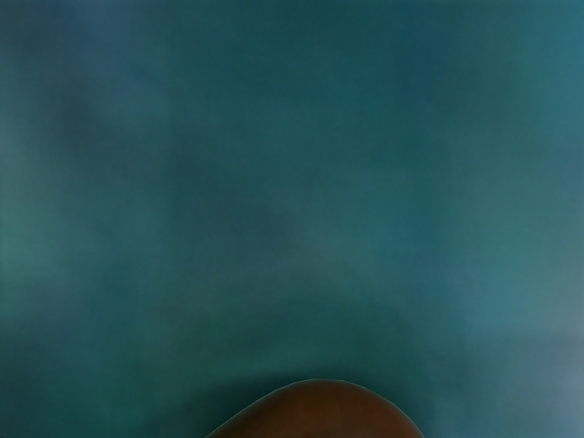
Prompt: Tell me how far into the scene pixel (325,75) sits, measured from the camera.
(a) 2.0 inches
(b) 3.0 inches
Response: b

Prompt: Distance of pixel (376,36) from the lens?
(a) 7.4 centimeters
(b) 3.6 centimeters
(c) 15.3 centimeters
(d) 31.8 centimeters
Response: a

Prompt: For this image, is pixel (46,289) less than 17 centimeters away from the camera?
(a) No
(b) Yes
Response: b

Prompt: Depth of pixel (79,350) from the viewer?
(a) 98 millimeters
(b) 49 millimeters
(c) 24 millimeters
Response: a

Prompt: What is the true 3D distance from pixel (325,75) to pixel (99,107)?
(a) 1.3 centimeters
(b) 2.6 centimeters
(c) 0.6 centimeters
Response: b

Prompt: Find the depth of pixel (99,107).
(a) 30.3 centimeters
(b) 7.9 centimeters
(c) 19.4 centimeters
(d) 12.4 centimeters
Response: b

